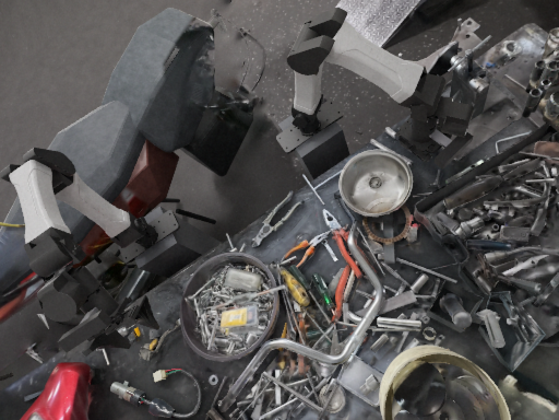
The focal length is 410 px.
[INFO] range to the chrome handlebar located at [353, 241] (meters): 1.01
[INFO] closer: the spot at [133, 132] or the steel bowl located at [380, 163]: steel bowl located at [380, 163]
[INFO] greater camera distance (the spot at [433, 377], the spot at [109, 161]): spot at [109, 161]
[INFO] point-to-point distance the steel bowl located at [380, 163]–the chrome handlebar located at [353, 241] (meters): 0.22
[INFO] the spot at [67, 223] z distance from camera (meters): 1.36
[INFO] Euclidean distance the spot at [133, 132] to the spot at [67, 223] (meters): 0.37
